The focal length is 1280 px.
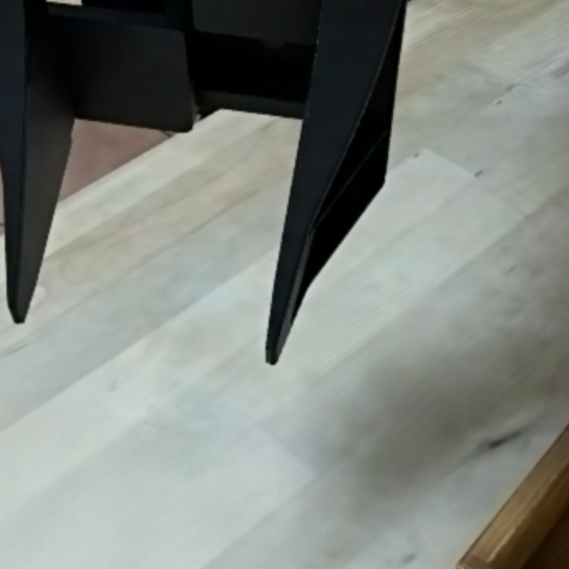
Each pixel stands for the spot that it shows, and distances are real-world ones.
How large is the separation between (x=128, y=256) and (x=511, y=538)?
23.5 centimetres

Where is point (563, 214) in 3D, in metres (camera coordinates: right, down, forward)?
(0.131, -0.033, 0.608)

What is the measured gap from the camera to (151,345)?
536 millimetres

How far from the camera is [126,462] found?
491mm

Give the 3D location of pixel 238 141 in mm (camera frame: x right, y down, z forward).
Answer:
(-23, -72, 639)

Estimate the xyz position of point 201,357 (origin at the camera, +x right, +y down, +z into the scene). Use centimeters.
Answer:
(-3.5, 3.0, 53.2)

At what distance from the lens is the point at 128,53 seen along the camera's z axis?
0.39 meters

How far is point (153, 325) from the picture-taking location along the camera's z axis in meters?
0.54

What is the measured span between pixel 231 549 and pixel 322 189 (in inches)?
6.60

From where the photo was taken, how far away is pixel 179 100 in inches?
15.91

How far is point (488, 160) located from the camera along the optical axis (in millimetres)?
636

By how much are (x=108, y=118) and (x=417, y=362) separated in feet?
0.60

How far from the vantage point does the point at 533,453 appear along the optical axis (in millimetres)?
503

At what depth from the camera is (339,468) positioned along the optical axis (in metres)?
0.49

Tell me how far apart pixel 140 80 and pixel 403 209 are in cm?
23.3

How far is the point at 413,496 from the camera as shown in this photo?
486mm

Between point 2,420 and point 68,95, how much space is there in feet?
0.51

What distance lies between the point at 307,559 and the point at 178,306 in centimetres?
13.9
